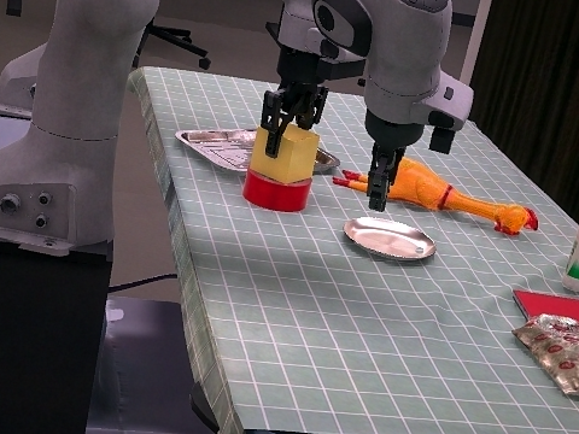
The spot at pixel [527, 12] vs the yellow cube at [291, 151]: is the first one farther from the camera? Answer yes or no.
Yes
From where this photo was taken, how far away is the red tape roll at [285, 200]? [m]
1.75 meters
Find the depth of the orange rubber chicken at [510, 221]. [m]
1.84 meters
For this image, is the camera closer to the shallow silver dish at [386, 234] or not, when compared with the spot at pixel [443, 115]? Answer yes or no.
No
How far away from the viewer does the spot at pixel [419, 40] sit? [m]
1.31 meters
